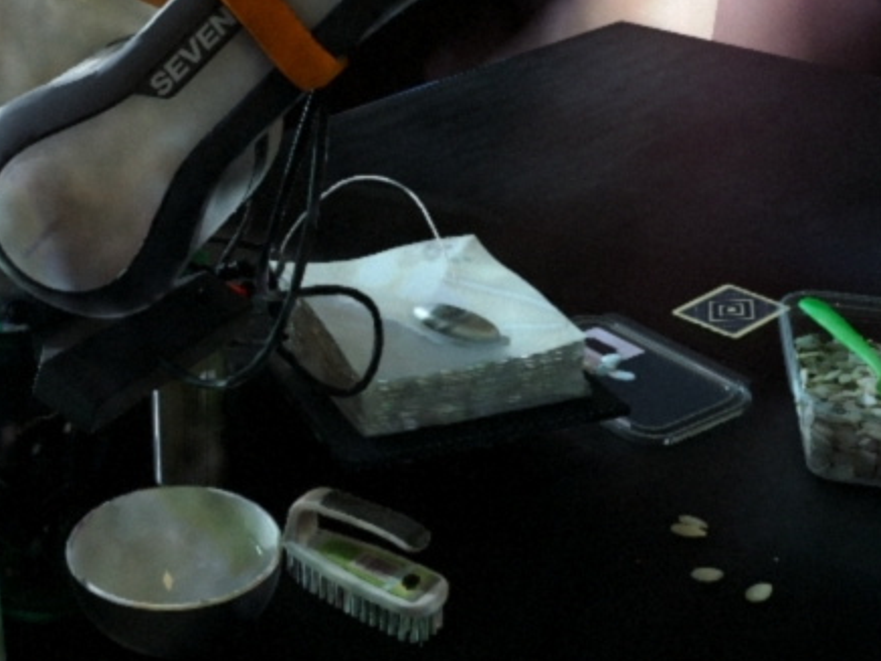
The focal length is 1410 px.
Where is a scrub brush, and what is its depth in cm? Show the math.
Pixel: (411, 591)
Endpoints: (287, 523), (446, 598)
Apparent size = sqrt((446 - 287)^2 + (598 - 523)^2) = 176 px
True size: about 10.4 cm
Depth = focal length * true size / apparent size = 1410 * 10.4 / 176 = 83.3 cm
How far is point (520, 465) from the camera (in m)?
0.963
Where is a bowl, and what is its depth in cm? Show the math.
Pixel: (211, 575)
Endpoints: (68, 574), (280, 574)
Apparent size = 280 - 68 = 212 px
True size: about 11.0 cm
Depth = focal length * true size / apparent size = 1410 * 11.0 / 212 = 73.2 cm
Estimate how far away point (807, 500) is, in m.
0.939
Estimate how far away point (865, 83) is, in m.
1.813
